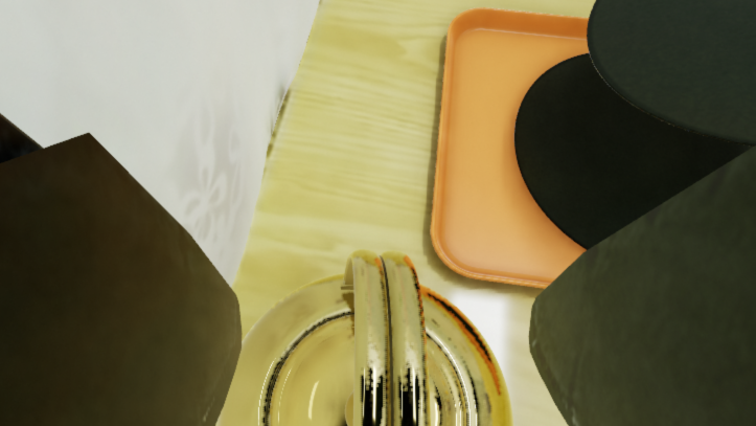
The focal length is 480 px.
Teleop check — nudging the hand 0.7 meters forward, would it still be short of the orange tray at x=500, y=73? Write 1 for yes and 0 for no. 0
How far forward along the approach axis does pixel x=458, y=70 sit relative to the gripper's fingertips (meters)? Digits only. 0.298
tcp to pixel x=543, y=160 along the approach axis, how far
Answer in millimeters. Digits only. 242
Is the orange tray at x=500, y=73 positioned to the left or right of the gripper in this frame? right
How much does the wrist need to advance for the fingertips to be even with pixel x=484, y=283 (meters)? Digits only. 0.187
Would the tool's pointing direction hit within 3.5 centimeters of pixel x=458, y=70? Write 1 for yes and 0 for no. 0
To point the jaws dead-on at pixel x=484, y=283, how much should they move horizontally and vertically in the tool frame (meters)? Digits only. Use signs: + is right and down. 0.075, 0.097
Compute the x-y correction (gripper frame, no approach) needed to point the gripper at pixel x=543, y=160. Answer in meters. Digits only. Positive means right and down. 0.123, 0.033
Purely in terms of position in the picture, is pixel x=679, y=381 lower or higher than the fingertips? lower
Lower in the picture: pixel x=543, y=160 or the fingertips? the fingertips
